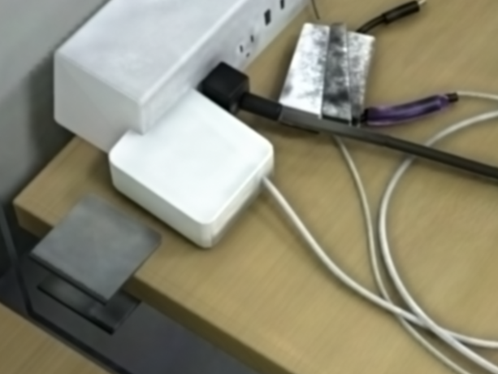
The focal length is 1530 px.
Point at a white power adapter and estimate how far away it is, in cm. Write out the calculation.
Position in the image: (214, 148)
Opposite edges: (156, 215), (227, 112)
Apparent span = √((227 - 156)² + (215 - 112)²) = 125 px
Real span ≈ 8.0 cm
Distance from the camera = focal length × real span / apparent span = 1530 × 8.0 / 125 = 97.9 cm
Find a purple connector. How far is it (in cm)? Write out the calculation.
Position in the image: (443, 102)
Opposite edges: (367, 117), (458, 101)
Apparent span = √((458 - 367)² + (117 - 101)²) = 92 px
Real span ≈ 6.4 cm
Distance from the camera = focal length × real span / apparent span = 1530 × 6.4 / 92 = 106.4 cm
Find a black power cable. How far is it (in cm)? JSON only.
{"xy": [229, 85], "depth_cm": 97.9}
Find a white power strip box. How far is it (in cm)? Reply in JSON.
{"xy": [236, 14], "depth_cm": 98.9}
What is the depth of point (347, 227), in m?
0.970
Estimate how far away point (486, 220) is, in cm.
97.7
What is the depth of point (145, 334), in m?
1.413
